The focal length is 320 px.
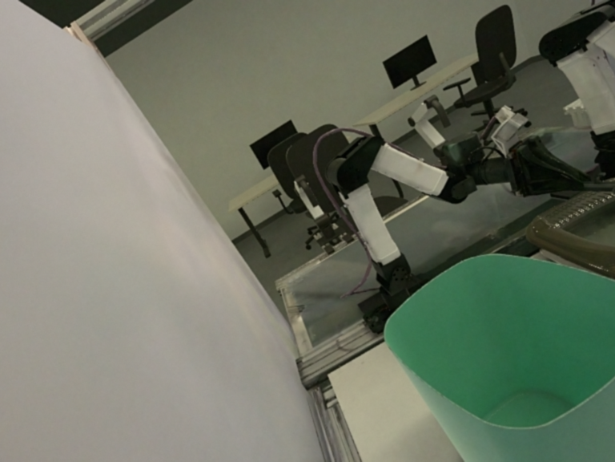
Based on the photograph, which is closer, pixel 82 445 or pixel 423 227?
pixel 82 445

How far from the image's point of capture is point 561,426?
0.274m

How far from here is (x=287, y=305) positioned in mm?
1123

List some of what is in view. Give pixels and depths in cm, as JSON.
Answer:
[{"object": "green waste bin", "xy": [539, 329], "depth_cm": 47.9}]

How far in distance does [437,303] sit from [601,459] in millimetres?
212

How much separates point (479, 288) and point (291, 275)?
0.898 metres

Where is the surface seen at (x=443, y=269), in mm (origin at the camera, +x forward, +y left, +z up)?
(898, -357, -105)

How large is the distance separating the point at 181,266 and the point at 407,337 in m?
0.351

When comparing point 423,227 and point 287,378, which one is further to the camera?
point 423,227

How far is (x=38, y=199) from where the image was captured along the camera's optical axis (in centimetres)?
25.5

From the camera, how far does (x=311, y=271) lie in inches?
49.41

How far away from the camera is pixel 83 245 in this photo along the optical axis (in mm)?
279

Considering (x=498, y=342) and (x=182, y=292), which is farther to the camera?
(x=498, y=342)

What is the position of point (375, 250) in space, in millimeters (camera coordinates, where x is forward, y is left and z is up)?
(752, -150, -46)

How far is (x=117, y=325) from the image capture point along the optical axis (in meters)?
0.264

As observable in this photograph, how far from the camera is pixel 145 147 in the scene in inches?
25.84

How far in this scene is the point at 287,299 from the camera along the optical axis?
1.156 metres

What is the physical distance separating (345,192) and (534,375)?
0.434m
